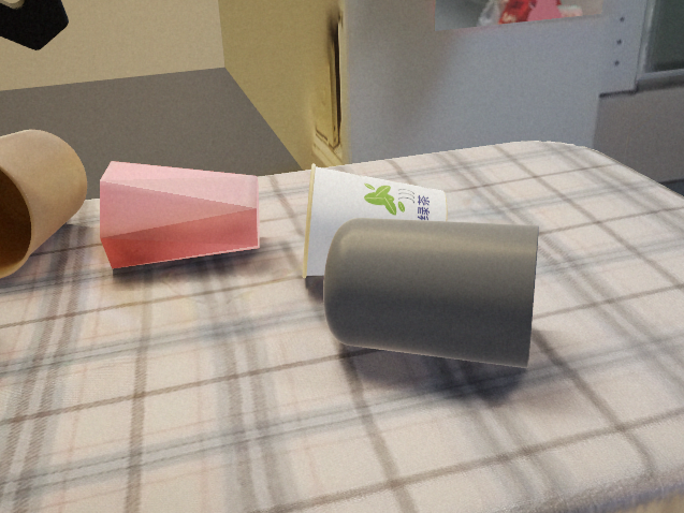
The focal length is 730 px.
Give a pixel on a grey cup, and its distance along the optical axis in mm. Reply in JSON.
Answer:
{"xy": [454, 278], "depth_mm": 350}

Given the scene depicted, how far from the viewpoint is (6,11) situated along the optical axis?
22.0 centimetres

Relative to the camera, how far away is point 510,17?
1.56 metres

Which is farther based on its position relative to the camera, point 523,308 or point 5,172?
point 5,172

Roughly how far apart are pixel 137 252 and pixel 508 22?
1288 mm

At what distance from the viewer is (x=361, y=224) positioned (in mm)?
379

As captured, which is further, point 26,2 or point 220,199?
point 220,199

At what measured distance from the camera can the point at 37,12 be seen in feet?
0.74

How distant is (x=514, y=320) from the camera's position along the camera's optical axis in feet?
1.12

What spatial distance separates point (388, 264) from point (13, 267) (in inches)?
10.56

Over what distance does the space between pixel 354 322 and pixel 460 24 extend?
129.6 centimetres

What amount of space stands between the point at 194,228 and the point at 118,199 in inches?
2.01

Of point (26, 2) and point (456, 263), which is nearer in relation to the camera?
point (26, 2)

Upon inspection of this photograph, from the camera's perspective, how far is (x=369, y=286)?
14.17 inches

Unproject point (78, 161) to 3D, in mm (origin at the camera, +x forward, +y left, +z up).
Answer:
(539, 195, 70)

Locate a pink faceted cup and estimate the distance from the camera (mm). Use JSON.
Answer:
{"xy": [130, 234], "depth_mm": 465}

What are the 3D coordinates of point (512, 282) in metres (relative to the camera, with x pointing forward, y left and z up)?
(0.343, -0.079, -0.012)

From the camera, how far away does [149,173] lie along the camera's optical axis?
480 millimetres

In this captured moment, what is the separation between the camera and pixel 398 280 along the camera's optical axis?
1.169 feet
